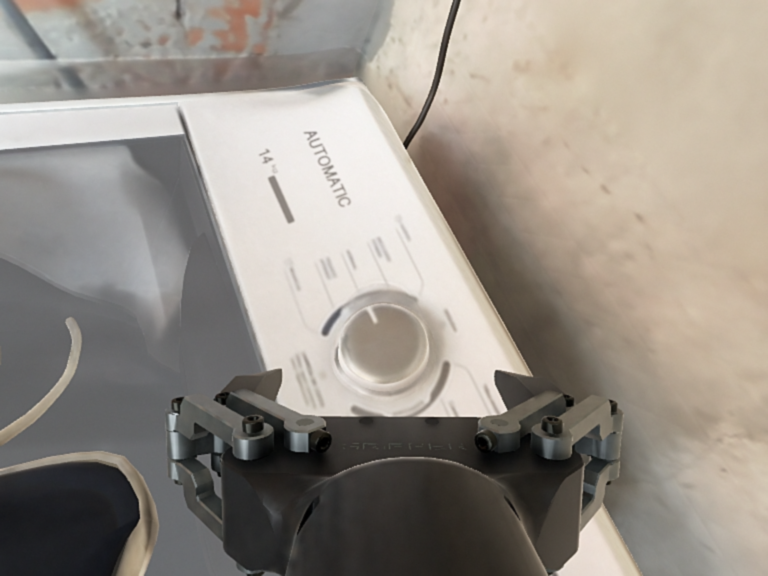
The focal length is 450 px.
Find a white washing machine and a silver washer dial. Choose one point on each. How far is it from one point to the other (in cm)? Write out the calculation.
White washing machine: at (280, 194), depth ≈ 36.5 cm
Silver washer dial: at (380, 336), depth ≈ 29.5 cm
Difference in the image plane ≈ 13.5 cm
Depth difference = 36.5 - 29.5 = 7.0 cm
Total distance = √(difference in the image plane² + depth difference²) = √(13.5² + 7.0²) = 15.2 cm
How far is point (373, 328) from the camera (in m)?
0.30
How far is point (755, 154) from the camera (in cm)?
30.3
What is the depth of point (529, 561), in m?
0.07
